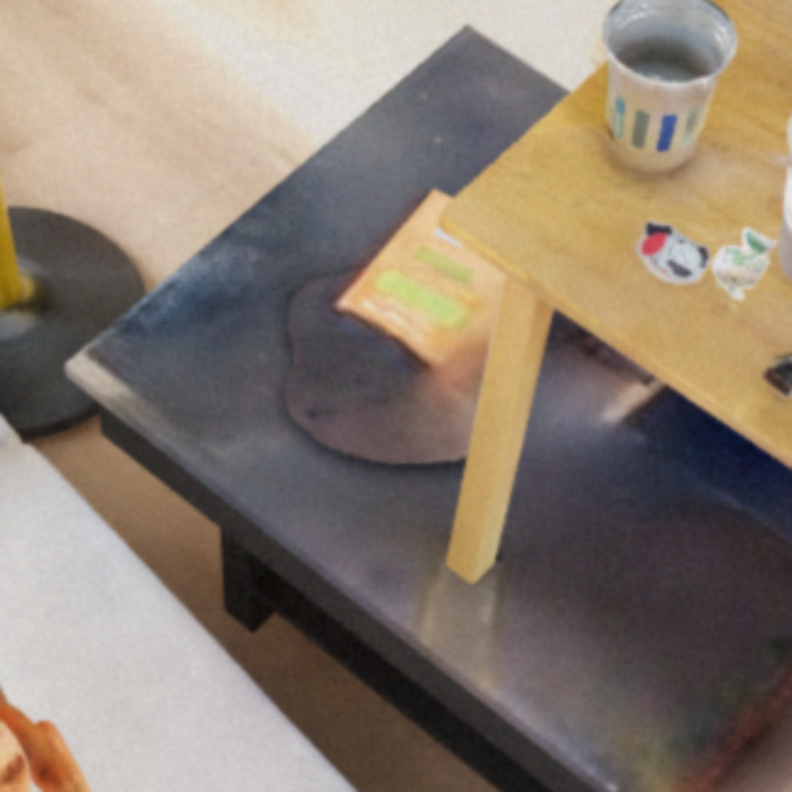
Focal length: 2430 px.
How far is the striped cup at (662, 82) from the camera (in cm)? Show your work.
Physical size: about 8.7 cm
Edges: (608, 59), (710, 102)
Apparent size = sqrt((710 - 608)^2 + (102 - 59)^2) = 111 px
Depth = focal length * physical size / apparent size = 2430 * 8.7 / 111 = 190.5 cm
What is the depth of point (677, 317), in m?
1.801
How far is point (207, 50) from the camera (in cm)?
323.8
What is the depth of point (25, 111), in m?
3.186
